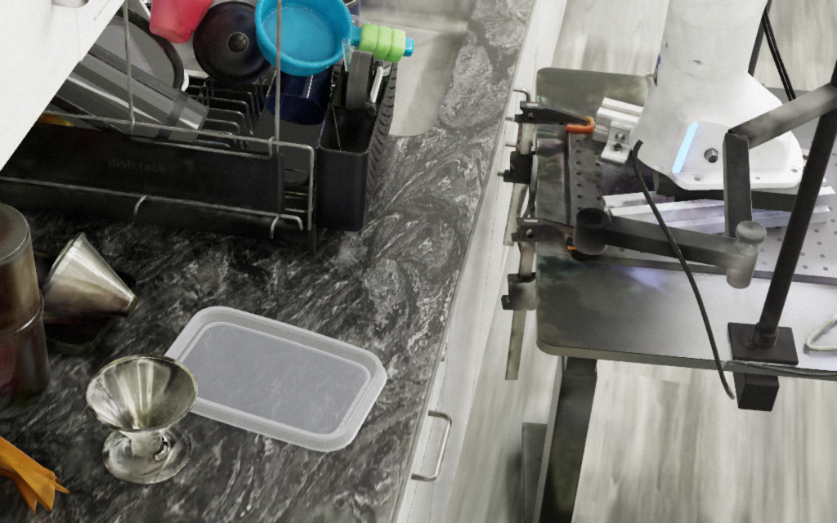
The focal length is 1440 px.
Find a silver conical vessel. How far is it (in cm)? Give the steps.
Position in the image: (123, 398)
Edge pixels: (131, 355), (166, 480)
Size in pixels = sqrt((166 - 131)^2 + (480 - 355)^2) = 130 px
Actual size: about 12.9 cm
Depth = focal length * actual size / size in pixels = 1440 * 12.9 / 130 = 142.9 cm
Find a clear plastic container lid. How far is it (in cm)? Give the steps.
Position in the image: (239, 382)
Edge pixels: (170, 347), (370, 408)
Size in pixels = sqrt((370 - 170)^2 + (408 - 347)^2) = 209 px
Actual size: about 23.1 cm
Depth = focal length * actual size / size in pixels = 1440 * 23.1 / 209 = 159.2 cm
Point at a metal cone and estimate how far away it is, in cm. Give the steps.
Position in the image: (83, 273)
Edge pixels: (88, 315), (92, 246)
Size in pixels = sqrt((92 - 88)^2 + (315 - 246)^2) = 69 px
Actual size: about 7.5 cm
Depth = focal length * actual size / size in pixels = 1440 * 7.5 / 69 = 156.5 cm
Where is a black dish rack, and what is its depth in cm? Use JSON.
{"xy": [247, 194], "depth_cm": 163.5}
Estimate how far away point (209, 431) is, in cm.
147.6
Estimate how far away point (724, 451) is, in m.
2.696
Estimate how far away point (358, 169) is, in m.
1.604
